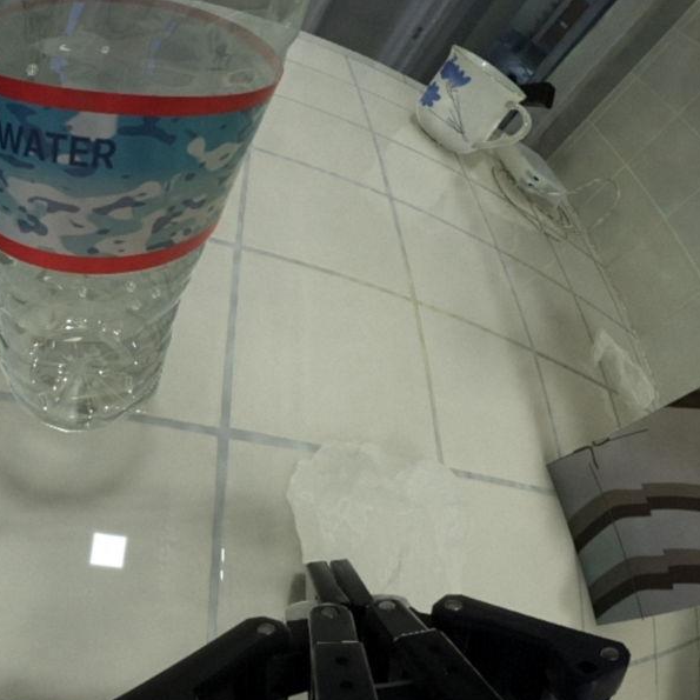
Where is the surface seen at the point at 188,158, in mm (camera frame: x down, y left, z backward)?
(-33, 25, -73)

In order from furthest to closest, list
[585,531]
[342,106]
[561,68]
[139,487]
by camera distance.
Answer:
[561,68] → [342,106] → [585,531] → [139,487]

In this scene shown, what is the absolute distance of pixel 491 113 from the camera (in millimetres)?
438

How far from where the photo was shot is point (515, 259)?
41.5 cm

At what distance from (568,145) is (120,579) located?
0.799 meters

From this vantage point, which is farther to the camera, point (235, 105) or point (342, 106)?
point (342, 106)

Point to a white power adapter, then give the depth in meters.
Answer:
(547, 186), 0.522 meters

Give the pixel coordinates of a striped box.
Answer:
(670, 505)

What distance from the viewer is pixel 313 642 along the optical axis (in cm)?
9.8

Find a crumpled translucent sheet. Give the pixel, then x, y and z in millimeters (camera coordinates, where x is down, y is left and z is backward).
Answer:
(633,392), at (24, -258, -381)

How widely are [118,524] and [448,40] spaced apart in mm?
1625

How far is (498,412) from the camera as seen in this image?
27.9 centimetres

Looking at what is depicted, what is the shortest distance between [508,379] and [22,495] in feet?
0.917

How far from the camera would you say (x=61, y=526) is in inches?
5.14

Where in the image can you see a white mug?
(458, 110)

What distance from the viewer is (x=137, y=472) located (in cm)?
15.6

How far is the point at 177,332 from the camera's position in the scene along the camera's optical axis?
0.647ft

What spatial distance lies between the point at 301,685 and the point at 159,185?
4.78 inches

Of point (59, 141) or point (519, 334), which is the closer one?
point (59, 141)

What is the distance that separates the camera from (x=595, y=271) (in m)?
0.541

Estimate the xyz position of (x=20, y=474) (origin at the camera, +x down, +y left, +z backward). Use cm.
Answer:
(4.0, 11.4, -13.2)
